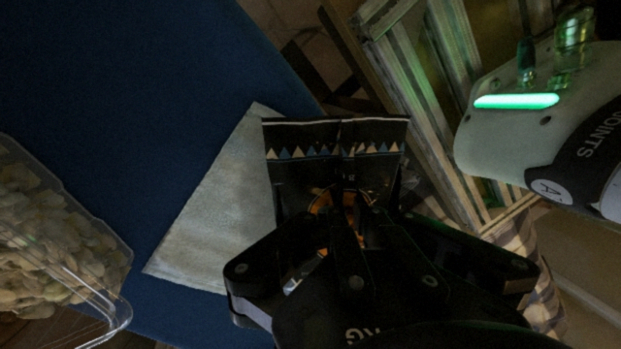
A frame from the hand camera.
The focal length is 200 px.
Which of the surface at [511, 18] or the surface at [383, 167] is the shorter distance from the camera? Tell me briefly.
Should be the surface at [383, 167].
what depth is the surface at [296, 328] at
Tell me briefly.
Its depth is about 2.4 inches.
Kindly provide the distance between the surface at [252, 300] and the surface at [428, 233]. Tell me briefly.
Estimated: 3.7 inches.
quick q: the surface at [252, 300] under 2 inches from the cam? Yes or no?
No.
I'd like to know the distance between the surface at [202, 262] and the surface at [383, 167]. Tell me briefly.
approx 8.7 inches
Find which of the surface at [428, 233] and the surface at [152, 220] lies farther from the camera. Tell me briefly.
That's the surface at [152, 220].
